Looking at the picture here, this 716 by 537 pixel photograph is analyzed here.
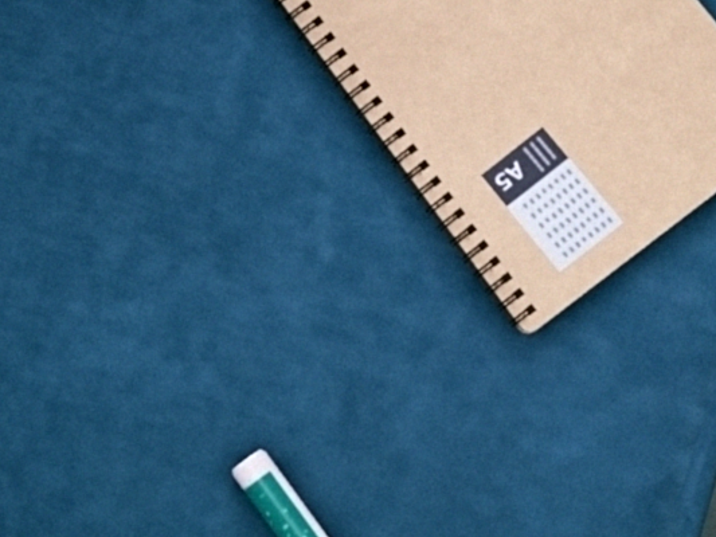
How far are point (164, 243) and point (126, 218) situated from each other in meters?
0.020

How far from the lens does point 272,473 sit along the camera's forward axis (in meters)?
1.469

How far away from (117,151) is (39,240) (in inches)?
2.06

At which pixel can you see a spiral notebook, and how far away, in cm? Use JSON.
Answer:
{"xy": [500, 49], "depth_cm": 150.8}

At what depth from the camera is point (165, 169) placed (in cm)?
150.0

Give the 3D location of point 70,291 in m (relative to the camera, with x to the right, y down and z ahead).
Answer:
(-0.125, 0.010, 1.489)

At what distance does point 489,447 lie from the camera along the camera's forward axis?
149.5 centimetres

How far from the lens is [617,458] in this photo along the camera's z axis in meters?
1.499

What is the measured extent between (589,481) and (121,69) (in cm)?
27.4

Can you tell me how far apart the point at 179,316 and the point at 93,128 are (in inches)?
3.59

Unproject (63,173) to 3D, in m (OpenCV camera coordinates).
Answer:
(-0.129, -0.041, 1.496)

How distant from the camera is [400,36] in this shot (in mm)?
1506

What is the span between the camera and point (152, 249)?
1.495m

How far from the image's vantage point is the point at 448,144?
1501 millimetres

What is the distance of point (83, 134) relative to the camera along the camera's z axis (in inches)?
59.02
